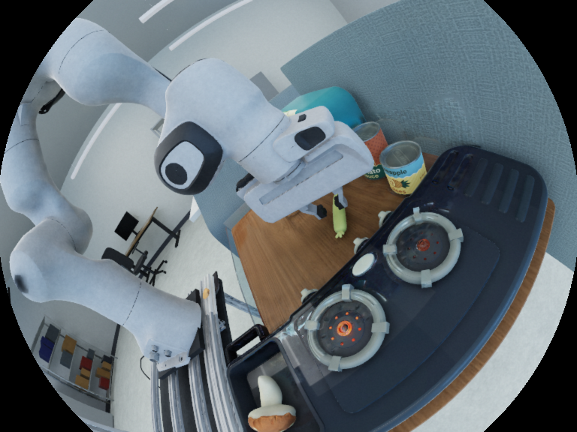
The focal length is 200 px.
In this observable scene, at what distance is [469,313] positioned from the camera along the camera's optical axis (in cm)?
10.2

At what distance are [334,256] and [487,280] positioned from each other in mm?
212

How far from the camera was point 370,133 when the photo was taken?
29.5 cm

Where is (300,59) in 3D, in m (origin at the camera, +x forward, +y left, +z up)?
(0.350, -0.026, 0.347)

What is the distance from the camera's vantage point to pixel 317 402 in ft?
0.420

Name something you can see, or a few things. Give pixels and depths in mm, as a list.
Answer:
- black stove [344,360]: 138 mm

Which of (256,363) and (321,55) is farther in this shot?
(321,55)

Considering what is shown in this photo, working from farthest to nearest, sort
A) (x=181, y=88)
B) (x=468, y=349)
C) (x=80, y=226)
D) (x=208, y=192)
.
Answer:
1. (x=208, y=192)
2. (x=80, y=226)
3. (x=181, y=88)
4. (x=468, y=349)

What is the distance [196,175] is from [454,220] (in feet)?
0.939

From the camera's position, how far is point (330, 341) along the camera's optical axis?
0.163 meters

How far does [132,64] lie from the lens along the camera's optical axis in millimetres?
164

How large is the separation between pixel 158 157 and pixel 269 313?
27.5 cm

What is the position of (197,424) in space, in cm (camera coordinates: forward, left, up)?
(18.9, 16.3, -37.1)

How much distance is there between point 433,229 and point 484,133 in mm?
167

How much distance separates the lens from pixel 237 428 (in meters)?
0.174

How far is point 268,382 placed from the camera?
176 mm

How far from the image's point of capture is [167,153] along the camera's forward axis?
7.52 inches
